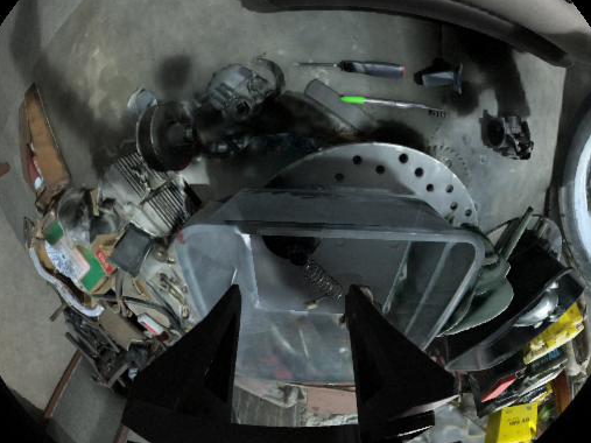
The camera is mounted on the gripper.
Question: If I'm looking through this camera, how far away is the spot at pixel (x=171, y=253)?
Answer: 13.0 in

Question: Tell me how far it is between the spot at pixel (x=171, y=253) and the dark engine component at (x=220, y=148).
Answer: 6.9 in

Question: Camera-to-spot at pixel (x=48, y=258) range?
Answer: 14.6 in

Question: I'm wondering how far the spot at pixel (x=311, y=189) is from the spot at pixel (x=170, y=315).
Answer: 13.6 in

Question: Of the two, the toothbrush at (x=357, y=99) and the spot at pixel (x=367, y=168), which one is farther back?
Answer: The toothbrush at (x=357, y=99)

